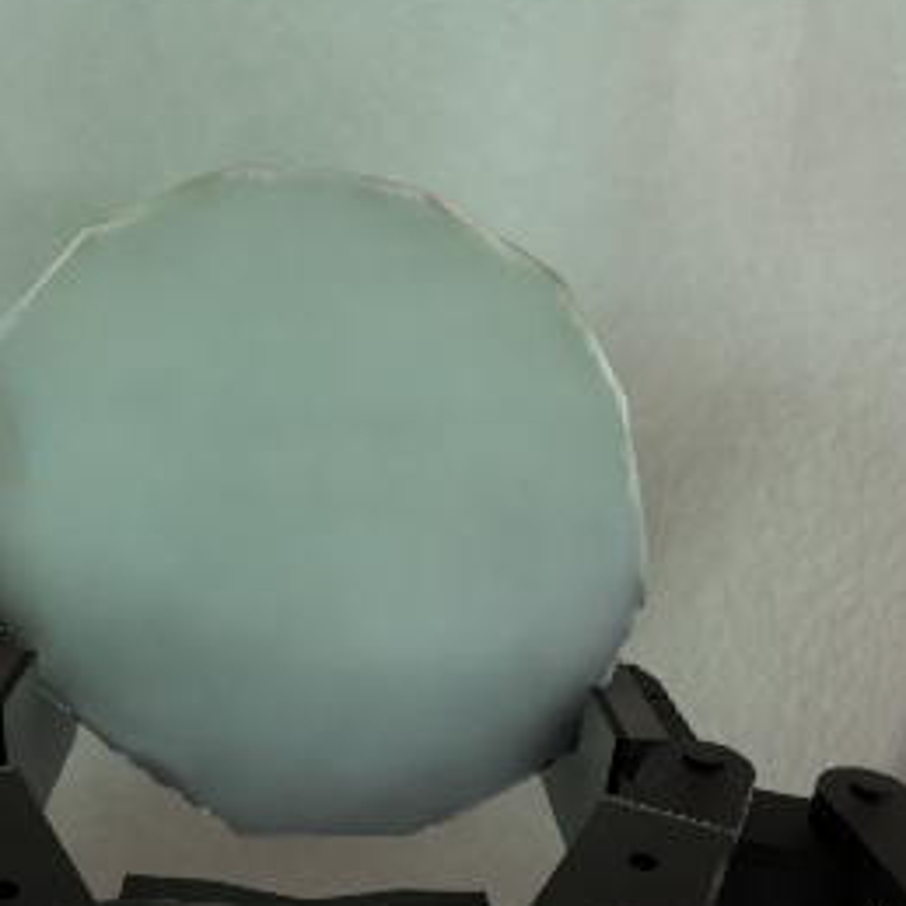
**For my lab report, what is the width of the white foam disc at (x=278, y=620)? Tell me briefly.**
It measures about 7.9 cm.

